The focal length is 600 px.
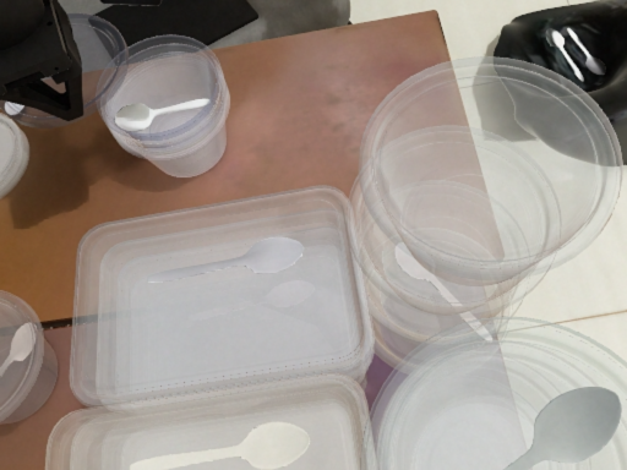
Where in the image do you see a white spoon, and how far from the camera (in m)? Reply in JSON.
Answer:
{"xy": [557, 39], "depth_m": 0.946}

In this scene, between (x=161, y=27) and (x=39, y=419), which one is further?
(x=161, y=27)

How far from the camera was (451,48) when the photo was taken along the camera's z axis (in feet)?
3.287

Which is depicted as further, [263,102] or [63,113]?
[263,102]

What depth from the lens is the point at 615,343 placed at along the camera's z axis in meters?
0.767

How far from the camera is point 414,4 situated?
1.053 m

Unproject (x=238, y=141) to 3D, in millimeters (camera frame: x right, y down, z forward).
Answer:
(-79, -98, 628)

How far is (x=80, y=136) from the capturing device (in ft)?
2.148

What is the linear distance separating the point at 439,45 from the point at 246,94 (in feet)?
0.708

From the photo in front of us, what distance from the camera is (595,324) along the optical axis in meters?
0.780

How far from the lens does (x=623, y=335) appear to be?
77.0 centimetres

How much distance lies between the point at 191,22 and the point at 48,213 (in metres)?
0.352

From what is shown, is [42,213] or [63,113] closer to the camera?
[63,113]

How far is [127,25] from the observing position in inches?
32.69

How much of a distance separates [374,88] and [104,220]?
1.019ft

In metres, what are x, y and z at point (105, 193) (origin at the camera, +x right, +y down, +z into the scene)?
(-0.214, -0.042, 0.618)

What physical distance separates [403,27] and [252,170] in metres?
0.240

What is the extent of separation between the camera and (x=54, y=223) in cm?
61.0
